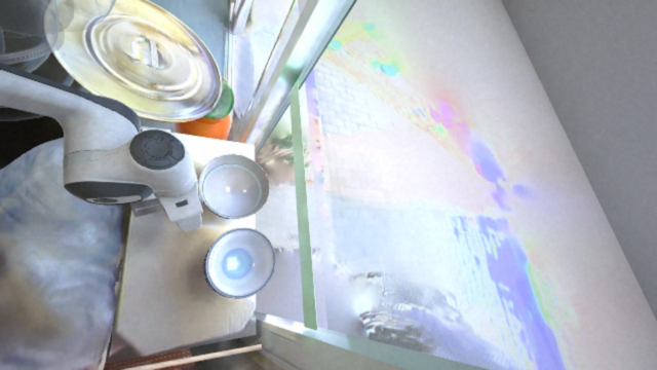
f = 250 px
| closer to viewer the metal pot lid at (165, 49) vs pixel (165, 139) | pixel (165, 139) |
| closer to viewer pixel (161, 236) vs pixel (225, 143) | pixel (161, 236) |
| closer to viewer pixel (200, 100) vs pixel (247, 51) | pixel (200, 100) |
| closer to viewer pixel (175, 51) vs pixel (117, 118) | pixel (117, 118) |
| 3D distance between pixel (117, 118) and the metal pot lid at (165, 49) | 73.4 cm |
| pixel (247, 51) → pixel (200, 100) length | 137.3 cm |
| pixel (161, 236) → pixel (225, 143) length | 37.5 cm |
